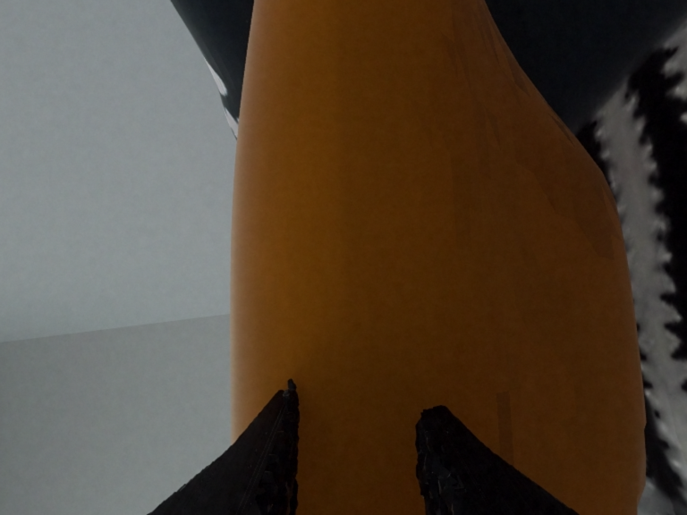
Quick one: depth of point 274,325?
Point 274,325 sits about 3.7 inches away.
Which object lies further away from the lens, point 538,244 or point 311,384?
Point 538,244 is deeper.
Find the distance between point 616,223 and the camera.
About 6.3 inches.
Of the two, point 498,212 and point 420,454, which is closest to the camera?
point 420,454
Compute the depth of point 504,181 in camera coordinates.
That's 4.3 inches.
how far between point 274,325 and point 538,244
Close to 3.0 inches.
